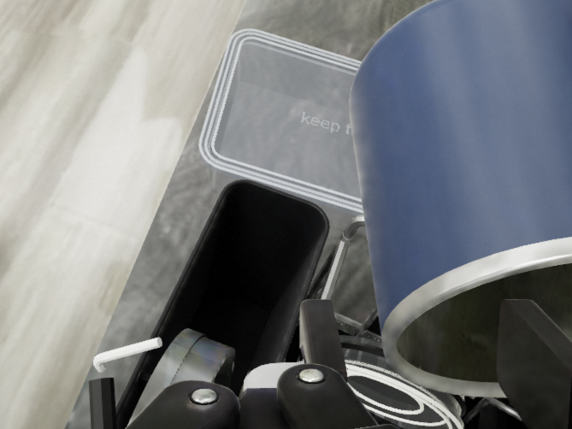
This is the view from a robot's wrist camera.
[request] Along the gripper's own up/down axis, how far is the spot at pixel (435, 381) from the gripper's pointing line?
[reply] About 31 millimetres down.
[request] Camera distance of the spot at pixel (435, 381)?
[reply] It's roughly 203 millimetres from the lens.
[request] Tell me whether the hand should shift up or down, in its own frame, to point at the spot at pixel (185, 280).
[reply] Move down.
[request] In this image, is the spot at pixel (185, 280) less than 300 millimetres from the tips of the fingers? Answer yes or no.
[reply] Yes
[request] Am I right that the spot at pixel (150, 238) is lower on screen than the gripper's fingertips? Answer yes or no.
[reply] No.
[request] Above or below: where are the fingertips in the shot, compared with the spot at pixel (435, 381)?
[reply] In the shot, the fingertips are above the spot at pixel (435, 381).
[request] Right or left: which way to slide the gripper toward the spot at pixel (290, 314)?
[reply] Confirmed: left.
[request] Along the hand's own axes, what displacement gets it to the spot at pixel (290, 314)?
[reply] You'd move 24 millimetres left, 65 millimetres down and 161 millimetres forward.
